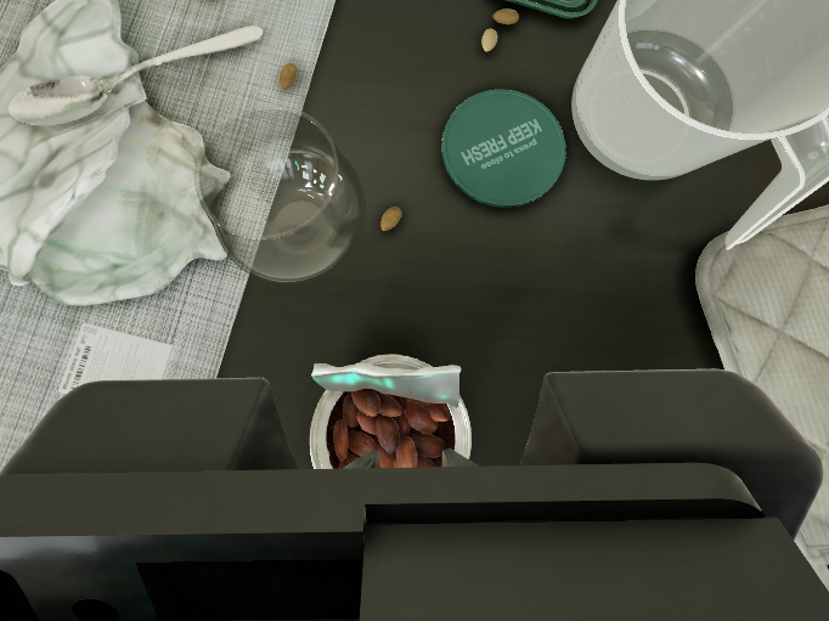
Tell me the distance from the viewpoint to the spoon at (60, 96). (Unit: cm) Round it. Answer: 36 centimeters
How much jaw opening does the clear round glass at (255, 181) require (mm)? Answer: 77 millimeters
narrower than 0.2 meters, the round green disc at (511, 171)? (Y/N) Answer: Y
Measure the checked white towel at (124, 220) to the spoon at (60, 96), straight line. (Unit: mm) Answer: 97 millimeters
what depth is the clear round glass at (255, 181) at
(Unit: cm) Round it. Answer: 35 centimeters
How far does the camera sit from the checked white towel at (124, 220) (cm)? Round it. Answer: 36 centimeters
